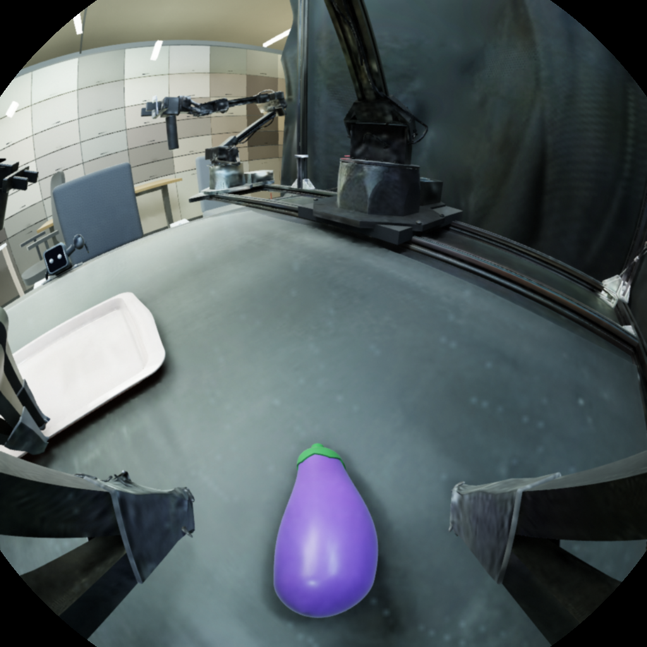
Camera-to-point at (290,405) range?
148mm
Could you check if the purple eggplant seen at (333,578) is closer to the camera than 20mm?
No
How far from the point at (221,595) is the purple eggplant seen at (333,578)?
59mm
